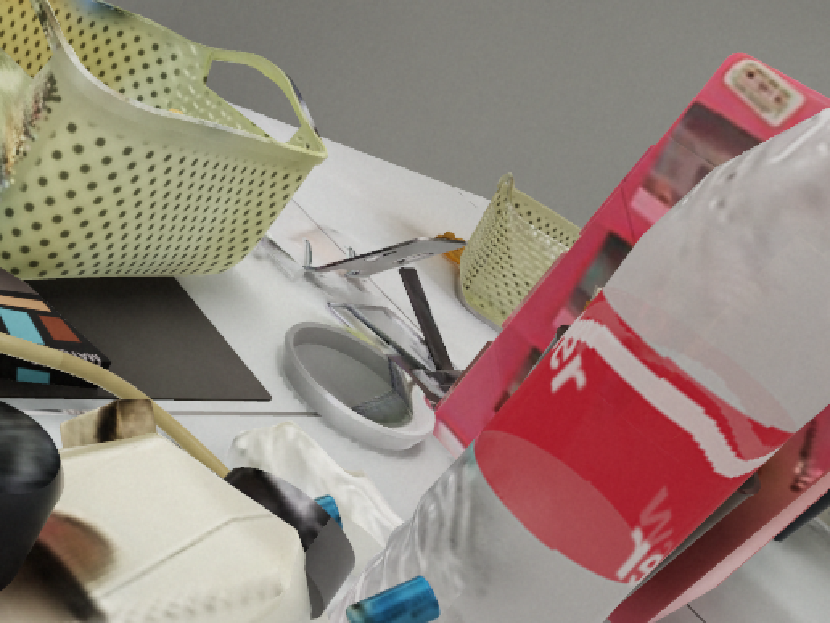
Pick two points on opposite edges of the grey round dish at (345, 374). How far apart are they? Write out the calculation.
Actual size ≈ 7.9 cm
Edges: (284, 340), (428, 436)
Size in pixels = √((428 - 284)² + (436 - 340)²) = 173 px
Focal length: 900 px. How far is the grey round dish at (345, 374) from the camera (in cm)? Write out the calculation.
Distance from the camera = focal length · actual size / size in pixels = 900 · 7.9 / 173 = 41.1 cm
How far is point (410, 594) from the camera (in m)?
0.208
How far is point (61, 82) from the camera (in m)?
0.289
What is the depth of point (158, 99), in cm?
45.8
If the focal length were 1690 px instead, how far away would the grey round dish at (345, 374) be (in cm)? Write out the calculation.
Distance from the camera = focal length · actual size / size in pixels = 1690 · 7.9 / 173 = 77.2 cm
